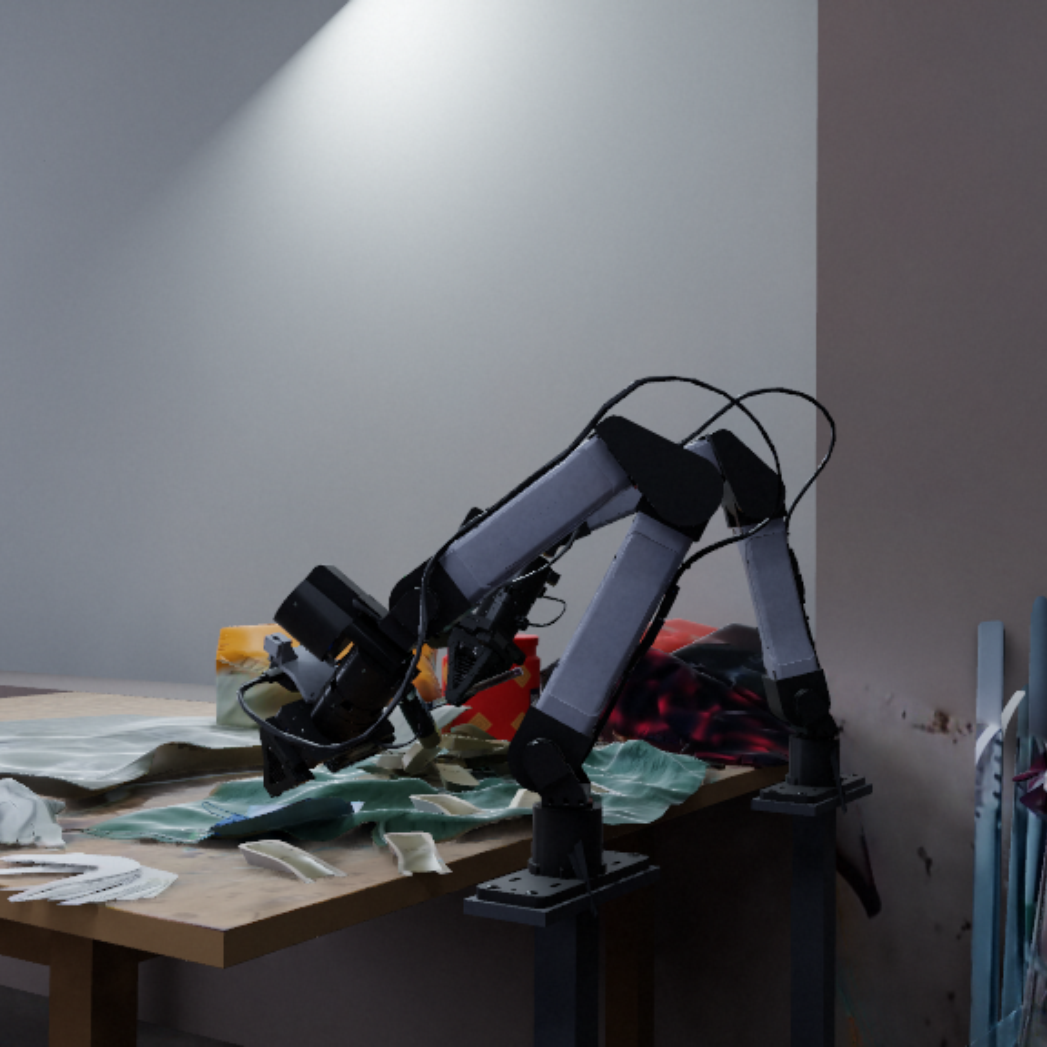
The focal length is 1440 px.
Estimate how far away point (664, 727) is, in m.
2.25
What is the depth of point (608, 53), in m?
2.92
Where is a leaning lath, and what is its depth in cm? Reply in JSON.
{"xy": [991, 689], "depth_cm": 214.7}
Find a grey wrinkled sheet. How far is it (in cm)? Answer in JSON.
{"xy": [97, 755], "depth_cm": 210.5}
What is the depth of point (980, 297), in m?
2.21
